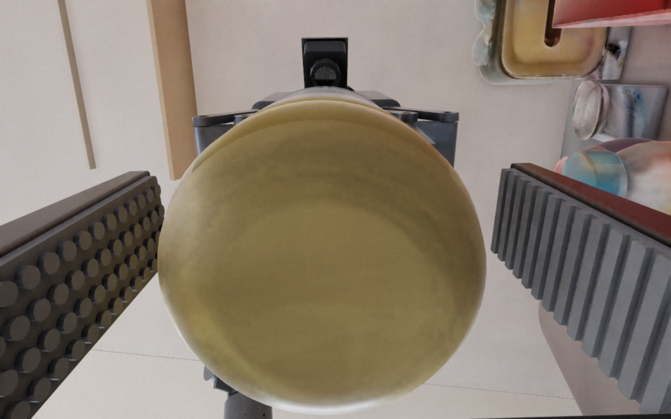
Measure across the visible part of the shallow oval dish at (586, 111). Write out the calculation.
Real size ≈ 7.5 cm
Edge pixels: (586, 139), (594, 79)
Apparent size = √((594 - 586)² + (139 - 79)²) = 61 px
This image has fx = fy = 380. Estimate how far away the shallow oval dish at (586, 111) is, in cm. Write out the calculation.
Depth = focal length × real size / apparent size = 380 × 7.5 / 61 = 46.7 cm
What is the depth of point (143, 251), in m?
0.081
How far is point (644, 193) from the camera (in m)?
0.227
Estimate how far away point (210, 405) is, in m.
0.912
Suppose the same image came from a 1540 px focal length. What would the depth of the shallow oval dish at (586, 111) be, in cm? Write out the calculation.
Depth = focal length × real size / apparent size = 1540 × 7.5 / 61 = 189.3 cm
